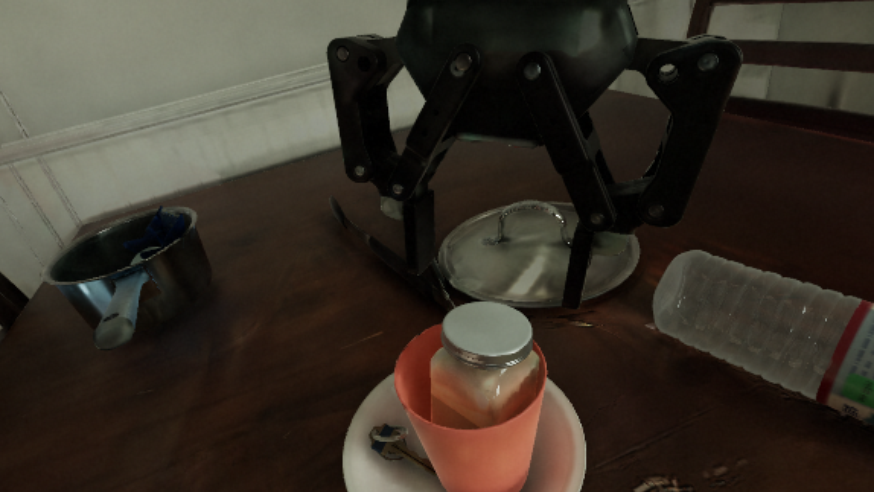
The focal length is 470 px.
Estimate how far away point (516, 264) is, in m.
0.44
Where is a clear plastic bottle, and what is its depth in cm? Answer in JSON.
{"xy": [835, 369], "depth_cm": 24.9}
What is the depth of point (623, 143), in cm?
66.4
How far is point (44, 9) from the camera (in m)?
0.70
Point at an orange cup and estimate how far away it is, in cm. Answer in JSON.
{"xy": [472, 480], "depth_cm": 23.8}
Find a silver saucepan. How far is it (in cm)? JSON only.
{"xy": [114, 299], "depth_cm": 36.9}
